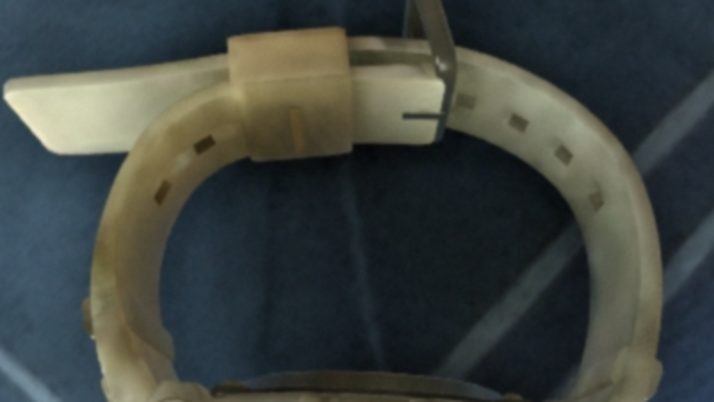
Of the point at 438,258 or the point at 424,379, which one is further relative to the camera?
the point at 438,258

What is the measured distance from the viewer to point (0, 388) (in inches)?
4.56

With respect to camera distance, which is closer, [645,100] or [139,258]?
[139,258]

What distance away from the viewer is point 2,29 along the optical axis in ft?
0.406

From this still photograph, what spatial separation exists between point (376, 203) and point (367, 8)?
0.096 ft

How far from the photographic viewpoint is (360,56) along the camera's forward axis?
3.99 inches

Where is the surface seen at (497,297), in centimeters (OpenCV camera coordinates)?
(1.9, 1.3, 11.6)

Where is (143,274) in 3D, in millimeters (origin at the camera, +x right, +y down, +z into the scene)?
(-25, 9, 102)

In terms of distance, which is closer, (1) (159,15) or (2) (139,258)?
(2) (139,258)

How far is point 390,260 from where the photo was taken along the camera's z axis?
0.386 feet

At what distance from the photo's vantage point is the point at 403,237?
0.387ft

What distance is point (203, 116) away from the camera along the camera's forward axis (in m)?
0.100

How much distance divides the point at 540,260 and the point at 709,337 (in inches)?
1.02

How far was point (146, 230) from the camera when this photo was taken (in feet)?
0.336

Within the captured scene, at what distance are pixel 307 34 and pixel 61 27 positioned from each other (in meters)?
0.043

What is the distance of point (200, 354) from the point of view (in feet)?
0.381

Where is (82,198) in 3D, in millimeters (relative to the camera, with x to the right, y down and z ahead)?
(-38, 0, 119)

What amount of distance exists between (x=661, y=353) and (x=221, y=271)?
0.062 meters

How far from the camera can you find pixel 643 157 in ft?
0.390

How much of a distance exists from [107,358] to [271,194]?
0.133 ft

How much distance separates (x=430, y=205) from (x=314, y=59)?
3.1 cm
